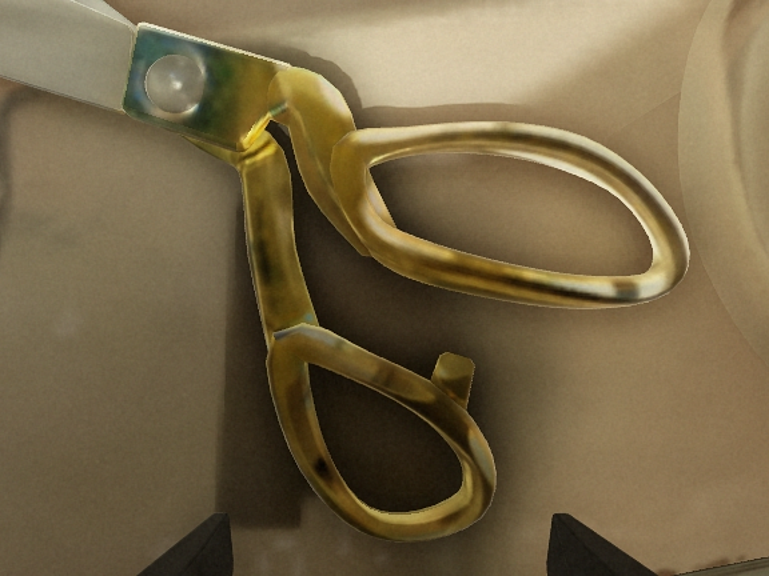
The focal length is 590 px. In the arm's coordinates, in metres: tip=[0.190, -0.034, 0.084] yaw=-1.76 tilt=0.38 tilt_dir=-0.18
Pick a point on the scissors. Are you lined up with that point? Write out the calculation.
Scissors: at (136, 70)
Going straight down, the gripper lands at: (386, 496)
Gap right in the picture ≈ -0.057 m
Gap up in the picture ≈ 0.101 m
Picture right, in the arm's axes = (cos(yaw), sin(yaw)) = (cos(-1.76), sin(-1.76)) = (-0.188, -0.982)
Picture up, in the arm's axes = (-sin(yaw), cos(yaw)) = (0.982, -0.188)
Move = gap right * picture right + gap up * picture up = -0.057 * (-0.188, -0.982) + 0.101 * (0.982, -0.188) = (0.110, 0.037) m
Target = tip + move = (0.190, -0.034) + (0.110, 0.037) = (0.300, 0.003) m
Distance to move = sqrt(0.110^2 + 0.037^2) = 0.116 m
Lined up (within 0.02 m)? 0.116 >= 0.02, so no
